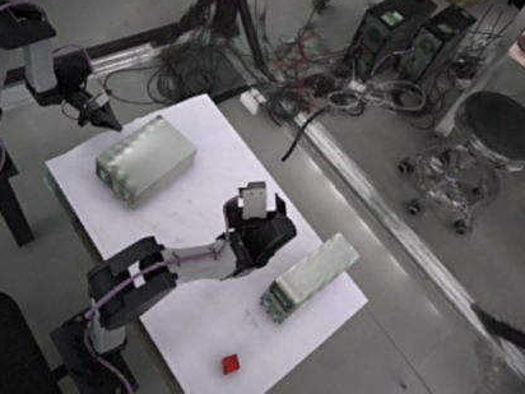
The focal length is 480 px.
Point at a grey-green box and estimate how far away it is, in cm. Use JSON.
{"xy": [124, 166], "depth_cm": 122.0}
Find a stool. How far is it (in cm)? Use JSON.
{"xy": [486, 128], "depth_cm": 179.8}
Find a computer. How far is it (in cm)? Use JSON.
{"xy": [382, 33], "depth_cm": 231.6}
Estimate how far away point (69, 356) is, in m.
1.027
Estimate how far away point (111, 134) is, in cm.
135.4
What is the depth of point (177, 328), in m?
1.113
